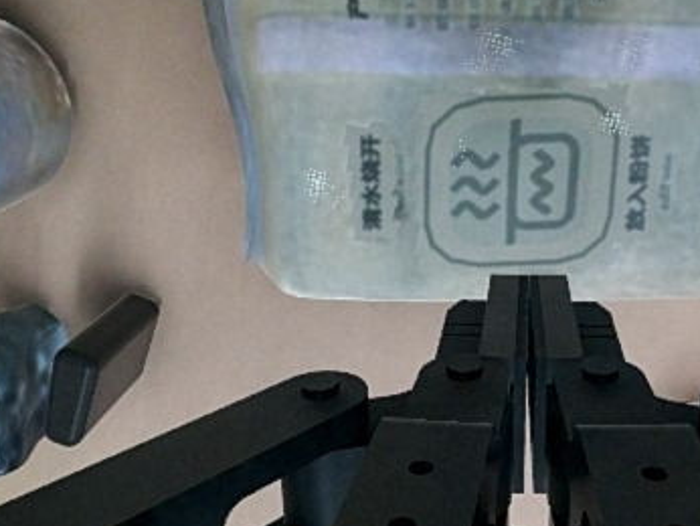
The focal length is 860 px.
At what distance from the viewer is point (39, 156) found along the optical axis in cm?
26.6

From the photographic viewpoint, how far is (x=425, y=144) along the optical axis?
0.191 metres

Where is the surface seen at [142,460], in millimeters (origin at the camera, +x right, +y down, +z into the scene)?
(-22, 21, 97)

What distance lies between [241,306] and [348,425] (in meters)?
0.199

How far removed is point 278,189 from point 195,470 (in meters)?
0.118

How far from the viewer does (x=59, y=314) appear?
1.034 ft

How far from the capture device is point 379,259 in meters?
0.203

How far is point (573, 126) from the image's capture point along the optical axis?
7.14 inches

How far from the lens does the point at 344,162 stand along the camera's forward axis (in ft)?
0.642

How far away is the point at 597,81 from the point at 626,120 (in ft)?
0.034

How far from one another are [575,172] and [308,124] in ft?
0.199

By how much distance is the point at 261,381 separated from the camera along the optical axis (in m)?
0.310

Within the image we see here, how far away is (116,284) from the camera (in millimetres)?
307

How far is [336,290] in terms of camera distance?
0.211 m

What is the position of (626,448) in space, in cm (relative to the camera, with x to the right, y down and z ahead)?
(2.7, 1.8, 8.3)

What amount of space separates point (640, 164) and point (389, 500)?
12.7 cm

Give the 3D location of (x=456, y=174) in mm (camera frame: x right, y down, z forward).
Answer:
(24, -20, 192)
